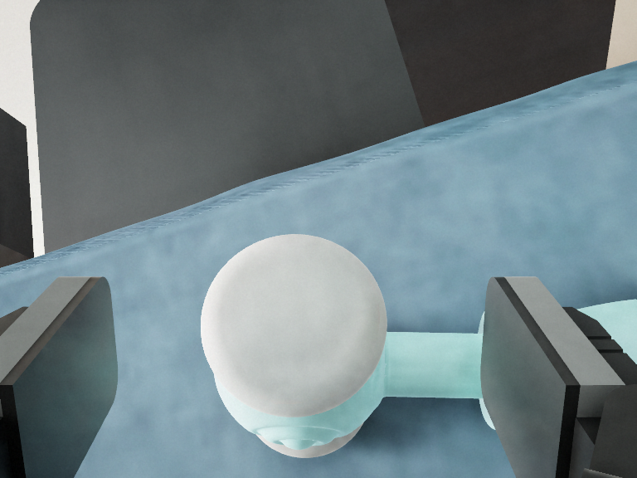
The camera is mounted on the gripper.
Question: Pick the farther one: the toy hammer @ (290, 301) or pixel (279, 65).
Answer: pixel (279, 65)

Question: Please give distance of the toy hammer @ (290, 301) from pixel (619, 245). (in centimeters) Round it.
Answer: 10 cm

Question: How long would a straight line from pixel (201, 414) to pixel (67, 409) be (centimeters)? Round it.
Answer: 11 cm

Question: Is pixel (201, 414) farther from the camera than pixel (67, 409)? Answer yes or no.
Answer: yes

Question: what is distance of pixel (179, 284) to the camera
(in centimeters) Round it.
Answer: 22 cm

Question: Order pixel (248, 290) and pixel (619, 245) by distance to the camera: which is closest?
Answer: pixel (248, 290)

